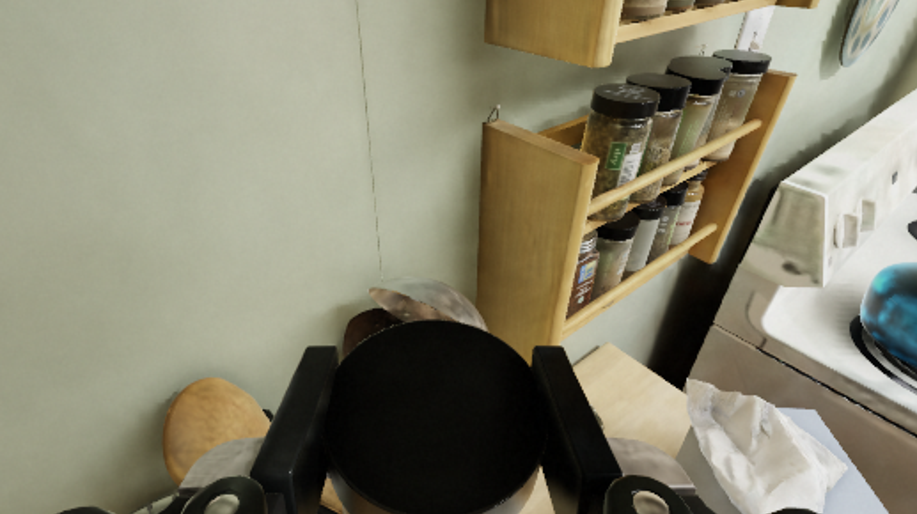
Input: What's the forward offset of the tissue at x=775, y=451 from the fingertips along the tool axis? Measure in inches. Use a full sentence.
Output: To be level with the tissue at x=775, y=451, the gripper must still advance 8.0 inches.
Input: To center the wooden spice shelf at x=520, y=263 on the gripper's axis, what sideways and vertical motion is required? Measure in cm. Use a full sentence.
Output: To line the gripper up with the wooden spice shelf at x=520, y=263 in its own frame, it should move 7.5 centimetres to the right and 8.4 centimetres down.
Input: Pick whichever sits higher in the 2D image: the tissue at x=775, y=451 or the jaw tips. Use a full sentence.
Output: In the 2D image, the jaw tips appear higher than the tissue at x=775, y=451.
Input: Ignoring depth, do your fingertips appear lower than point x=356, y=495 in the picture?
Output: No.
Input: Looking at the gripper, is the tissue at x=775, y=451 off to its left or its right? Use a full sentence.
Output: Relative to the end effector, the tissue at x=775, y=451 falls on the right.
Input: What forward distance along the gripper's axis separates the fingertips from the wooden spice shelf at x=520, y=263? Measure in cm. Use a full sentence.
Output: The axial distance from the jaws to the wooden spice shelf at x=520, y=263 is 24.3 centimetres.
